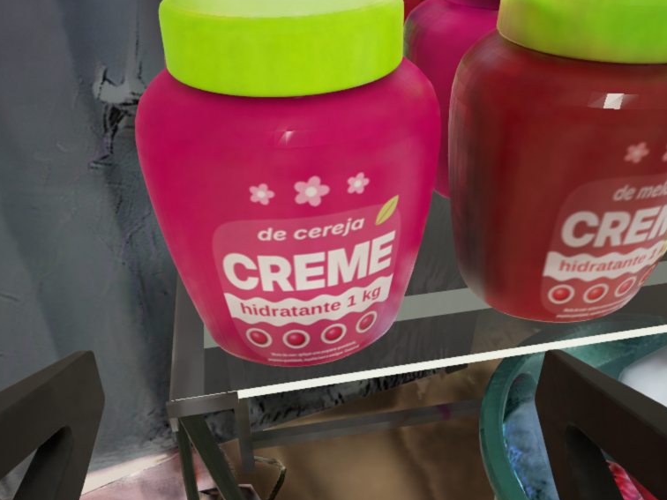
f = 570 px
Between the point at (33, 389) and the point at (445, 196), what's closest to the camera?
Answer:
the point at (33, 389)
What's the distance from my viewpoint to the point at (266, 63)? Answer in meters.
Answer:
0.174 m
How far off is the point at (49, 133) from whoever took this picture? Answer in meters.
Answer:
0.657 m
Is the point at (25, 93) nearer the camera than the point at (397, 162), or is it the reverse?
Answer:
the point at (397, 162)
Determine the distance from the point at (49, 133) to the point at (445, 196). Answer in meters.
Answer:
0.501 m
Give the depth of the point at (510, 3) relative to the camera. Answer in meters.
Answer:
0.224 m
